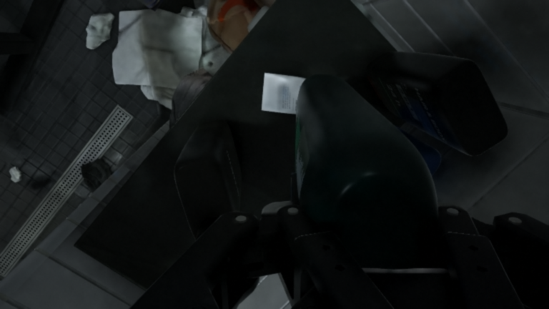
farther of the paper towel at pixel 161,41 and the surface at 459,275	the paper towel at pixel 161,41
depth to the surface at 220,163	29.0 cm
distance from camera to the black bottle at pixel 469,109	25.4 cm
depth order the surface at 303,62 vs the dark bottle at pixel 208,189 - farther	the surface at 303,62
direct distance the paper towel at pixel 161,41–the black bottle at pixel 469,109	113.1 cm
